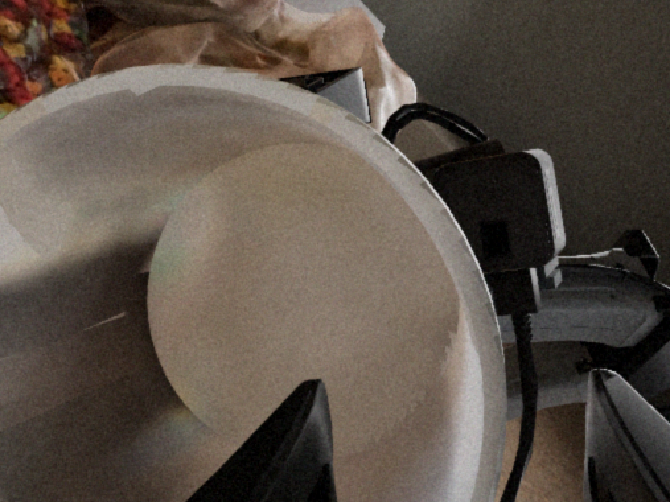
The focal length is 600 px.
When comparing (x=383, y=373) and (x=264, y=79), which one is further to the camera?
(x=383, y=373)

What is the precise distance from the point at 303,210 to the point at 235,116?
51mm

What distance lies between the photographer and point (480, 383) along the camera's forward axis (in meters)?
0.094

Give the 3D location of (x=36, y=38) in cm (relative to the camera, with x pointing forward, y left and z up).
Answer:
(57.0, 25.8, 19.2)

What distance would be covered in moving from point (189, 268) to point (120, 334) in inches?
0.90

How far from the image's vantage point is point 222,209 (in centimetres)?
17.6

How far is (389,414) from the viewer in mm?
171

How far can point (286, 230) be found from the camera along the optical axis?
0.563ft

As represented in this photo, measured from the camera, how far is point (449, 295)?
162mm

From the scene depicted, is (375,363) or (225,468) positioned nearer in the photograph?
(225,468)

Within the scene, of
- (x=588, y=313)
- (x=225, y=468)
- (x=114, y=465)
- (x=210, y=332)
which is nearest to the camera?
(x=225, y=468)

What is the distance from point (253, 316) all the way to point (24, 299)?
54mm

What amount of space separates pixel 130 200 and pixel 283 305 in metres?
0.048

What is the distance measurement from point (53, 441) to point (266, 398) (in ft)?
0.166

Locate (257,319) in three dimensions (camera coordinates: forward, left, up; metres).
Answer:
(0.178, 0.020, -0.018)

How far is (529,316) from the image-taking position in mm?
224

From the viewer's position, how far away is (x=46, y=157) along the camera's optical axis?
120 mm

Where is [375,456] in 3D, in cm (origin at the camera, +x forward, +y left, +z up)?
(16.5, -1.2, -5.2)

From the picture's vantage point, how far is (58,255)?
0.148 meters

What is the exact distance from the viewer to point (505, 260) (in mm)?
210

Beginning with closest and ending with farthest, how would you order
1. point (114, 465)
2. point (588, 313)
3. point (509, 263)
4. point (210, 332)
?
point (114, 465) → point (210, 332) → point (509, 263) → point (588, 313)

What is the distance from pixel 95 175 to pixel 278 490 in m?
0.087

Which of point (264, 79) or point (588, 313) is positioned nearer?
point (264, 79)
